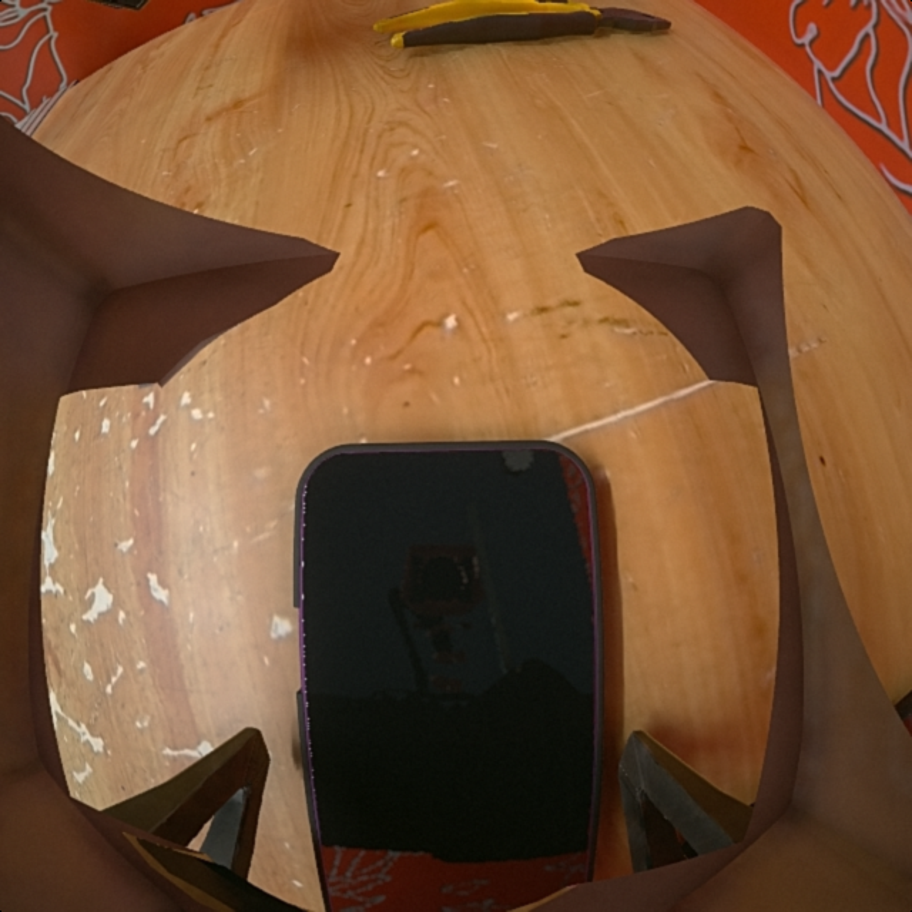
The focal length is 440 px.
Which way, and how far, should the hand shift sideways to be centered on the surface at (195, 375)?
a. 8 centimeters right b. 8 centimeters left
b
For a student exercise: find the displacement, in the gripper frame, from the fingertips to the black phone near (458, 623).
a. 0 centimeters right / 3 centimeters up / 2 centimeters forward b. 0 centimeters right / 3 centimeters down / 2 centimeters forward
a
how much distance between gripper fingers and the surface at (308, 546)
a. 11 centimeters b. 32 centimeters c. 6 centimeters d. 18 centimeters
c
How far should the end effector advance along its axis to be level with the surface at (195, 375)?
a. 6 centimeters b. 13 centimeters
a
